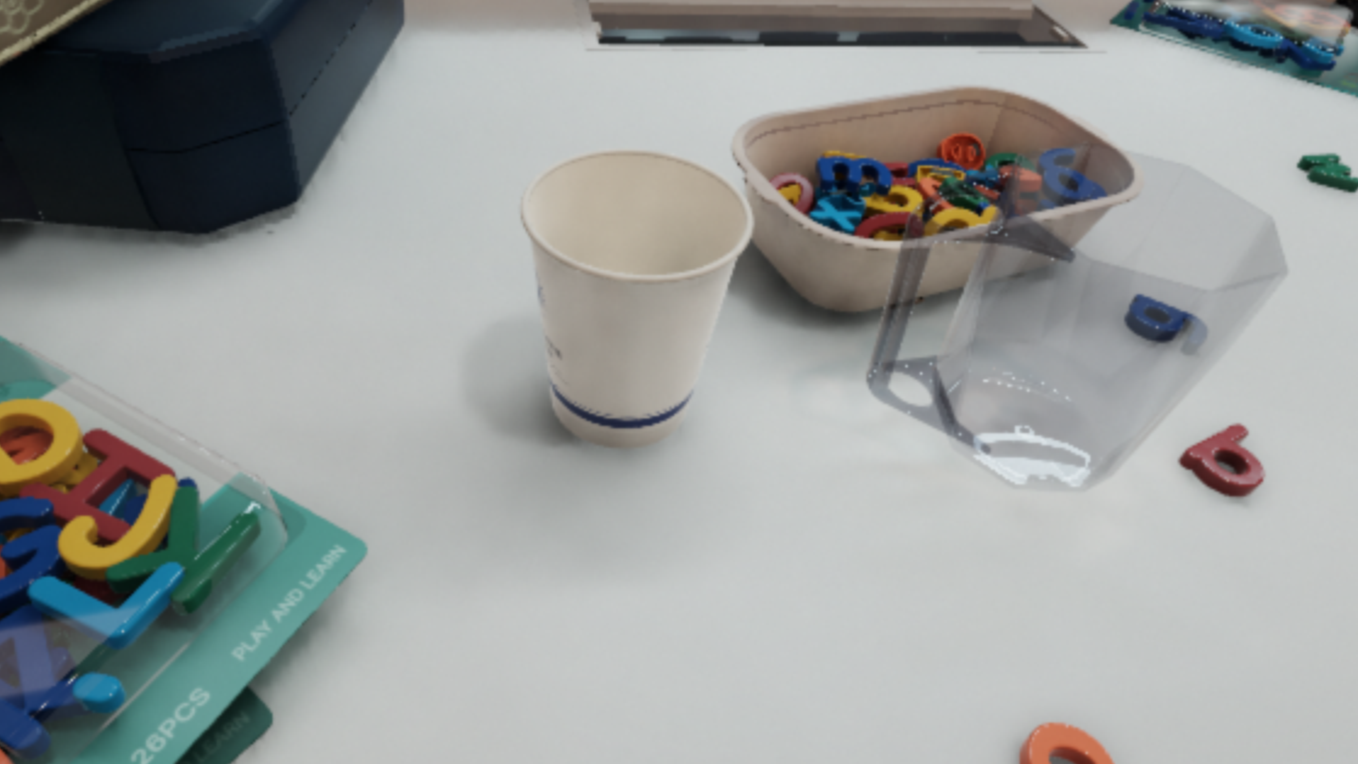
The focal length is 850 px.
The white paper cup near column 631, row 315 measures 62 mm across.
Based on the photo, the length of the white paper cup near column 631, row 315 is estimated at 103 mm.
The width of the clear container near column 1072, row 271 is 100 mm.
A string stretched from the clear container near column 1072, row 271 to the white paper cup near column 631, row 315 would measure 127 mm.
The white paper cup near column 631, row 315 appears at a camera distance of 256 mm.
